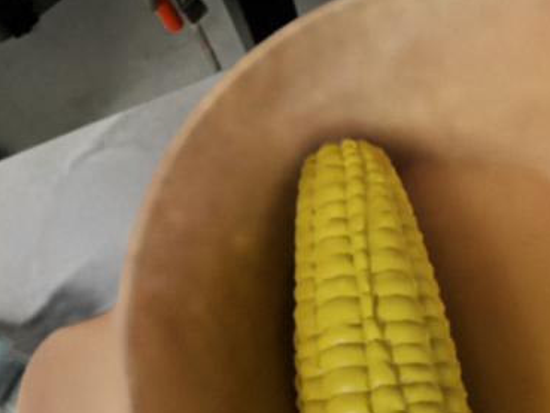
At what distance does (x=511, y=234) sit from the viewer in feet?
0.398

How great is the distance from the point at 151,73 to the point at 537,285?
136.9cm

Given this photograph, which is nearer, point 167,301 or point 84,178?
point 167,301

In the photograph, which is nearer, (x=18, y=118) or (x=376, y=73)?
(x=376, y=73)

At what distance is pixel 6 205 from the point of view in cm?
19.8

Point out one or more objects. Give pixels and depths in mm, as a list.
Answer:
- toy corn cob [379, 306]: 93 mm

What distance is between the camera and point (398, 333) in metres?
0.089

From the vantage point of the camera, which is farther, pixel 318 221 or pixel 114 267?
pixel 114 267

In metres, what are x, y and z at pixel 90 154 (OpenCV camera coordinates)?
(-0.068, -0.019, 0.199)

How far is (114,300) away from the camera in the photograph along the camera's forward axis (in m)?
0.175

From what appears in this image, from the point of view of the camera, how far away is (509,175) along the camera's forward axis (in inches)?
5.01

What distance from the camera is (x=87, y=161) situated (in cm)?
19.8

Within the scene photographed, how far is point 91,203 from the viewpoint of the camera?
0.626 ft

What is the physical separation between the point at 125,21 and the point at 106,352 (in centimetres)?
153.6

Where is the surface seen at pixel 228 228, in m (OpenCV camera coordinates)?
(-0.010, 0.005, 0.115)

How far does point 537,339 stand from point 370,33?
0.074m

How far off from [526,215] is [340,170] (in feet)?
0.157

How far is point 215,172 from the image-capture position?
0.106 meters
